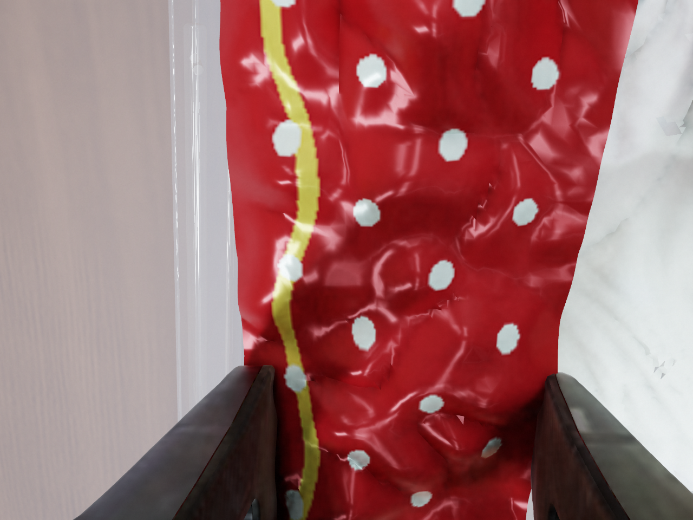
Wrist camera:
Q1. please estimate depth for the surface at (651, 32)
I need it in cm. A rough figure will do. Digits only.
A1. 12

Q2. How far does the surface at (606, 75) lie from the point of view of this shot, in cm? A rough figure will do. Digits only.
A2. 8

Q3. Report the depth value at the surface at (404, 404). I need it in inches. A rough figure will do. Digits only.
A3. 4

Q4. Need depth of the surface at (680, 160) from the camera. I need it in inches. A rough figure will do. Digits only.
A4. 5

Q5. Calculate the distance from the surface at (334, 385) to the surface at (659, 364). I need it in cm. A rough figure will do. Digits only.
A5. 7

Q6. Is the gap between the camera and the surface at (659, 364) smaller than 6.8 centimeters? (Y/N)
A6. N

